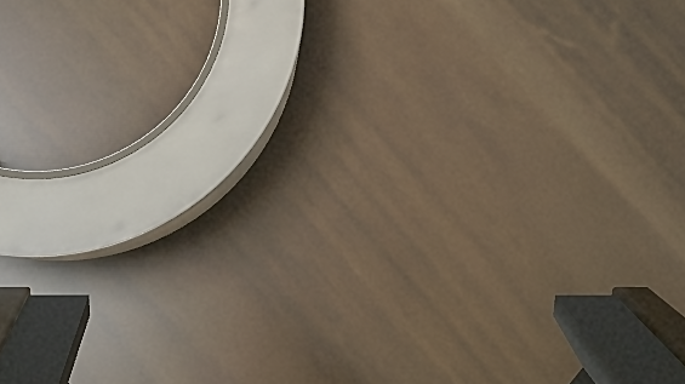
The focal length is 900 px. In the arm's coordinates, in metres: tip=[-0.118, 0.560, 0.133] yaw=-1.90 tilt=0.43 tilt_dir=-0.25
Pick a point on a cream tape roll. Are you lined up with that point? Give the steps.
Cream tape roll: at (178, 171)
Where the gripper would land: (291, 322)
Error right in the picture ≈ -0.024 m
Error up in the picture ≈ 0.031 m
Picture right, in the arm's axes = (cos(yaw), sin(yaw)) = (cos(-1.90), sin(-1.90)) = (-0.323, -0.946)
Picture up, in the arm's axes = (-sin(yaw), cos(yaw)) = (0.946, -0.323)
Move = error right · picture right + error up · picture up = -0.024 · (-0.323, -0.946) + 0.031 · (0.946, -0.323) = (0.037, 0.013) m
Goal = tip + move = (-0.118, 0.560) + (0.037, 0.013) = (-0.081, 0.573) m
Distance to move = √(0.037² + 0.013²) = 0.039 m
Lined up (within 0.02 m)? 0.039 ≥ 0.02, so no
